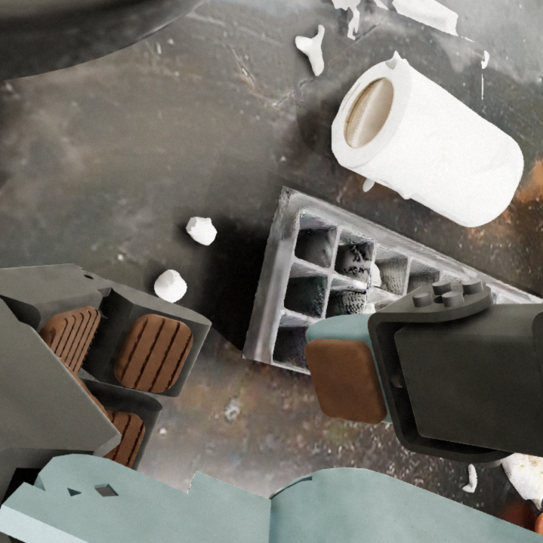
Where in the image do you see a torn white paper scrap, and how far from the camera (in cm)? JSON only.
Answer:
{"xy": [427, 11], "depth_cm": 45.4}

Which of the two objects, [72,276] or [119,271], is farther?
[119,271]

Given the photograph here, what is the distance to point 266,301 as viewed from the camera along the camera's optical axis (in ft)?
1.038

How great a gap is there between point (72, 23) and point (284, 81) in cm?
27.1

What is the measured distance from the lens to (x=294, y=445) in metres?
0.366

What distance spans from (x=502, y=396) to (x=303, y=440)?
0.865ft

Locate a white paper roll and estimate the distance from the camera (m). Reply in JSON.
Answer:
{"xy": [459, 170], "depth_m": 0.380}

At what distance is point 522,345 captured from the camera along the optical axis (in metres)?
0.111

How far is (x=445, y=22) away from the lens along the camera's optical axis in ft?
1.527

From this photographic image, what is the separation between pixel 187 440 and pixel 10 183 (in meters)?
0.148

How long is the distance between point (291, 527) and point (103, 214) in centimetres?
26.4

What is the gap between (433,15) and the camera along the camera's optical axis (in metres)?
0.458

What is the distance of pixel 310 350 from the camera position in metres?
0.149

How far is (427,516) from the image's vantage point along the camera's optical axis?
0.073 m

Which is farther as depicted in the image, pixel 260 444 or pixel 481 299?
pixel 260 444

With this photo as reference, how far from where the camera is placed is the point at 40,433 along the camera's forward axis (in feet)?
0.228

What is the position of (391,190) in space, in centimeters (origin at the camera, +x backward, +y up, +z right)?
(-42.6, 5.2, 7.7)

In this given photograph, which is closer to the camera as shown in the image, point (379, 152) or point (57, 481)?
point (57, 481)

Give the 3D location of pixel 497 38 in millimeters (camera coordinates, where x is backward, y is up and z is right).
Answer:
(-505, 178, 172)
